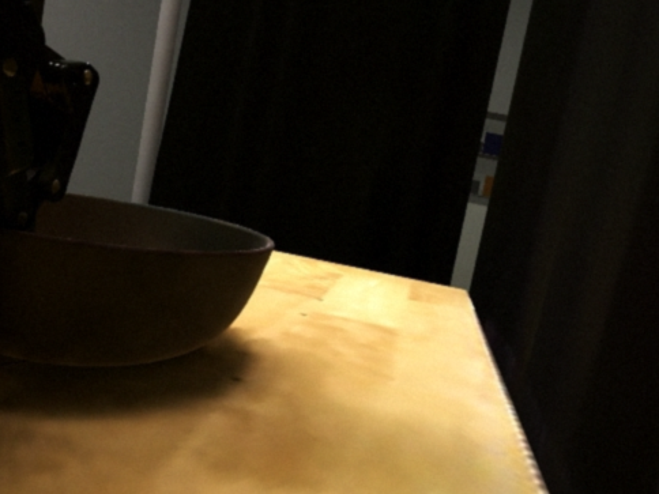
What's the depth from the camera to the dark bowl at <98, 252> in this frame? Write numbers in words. Nine inches
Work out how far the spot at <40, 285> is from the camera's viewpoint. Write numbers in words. Nine inches
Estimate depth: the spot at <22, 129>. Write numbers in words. Nine inches
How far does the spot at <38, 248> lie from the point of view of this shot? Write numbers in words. Nine inches
